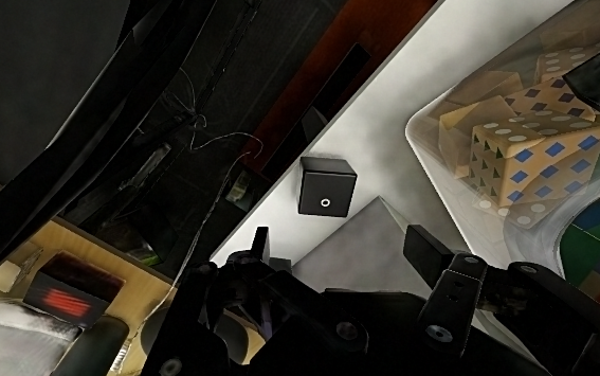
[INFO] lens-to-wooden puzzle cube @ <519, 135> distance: 9 inches
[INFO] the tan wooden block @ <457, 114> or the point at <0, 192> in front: The point at <0, 192>
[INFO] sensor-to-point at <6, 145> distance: 12 inches
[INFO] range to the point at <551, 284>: 4 inches
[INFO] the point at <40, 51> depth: 10 inches
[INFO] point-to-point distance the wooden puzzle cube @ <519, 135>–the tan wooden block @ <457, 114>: 4 inches
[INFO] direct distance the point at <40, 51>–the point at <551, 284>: 19 inches
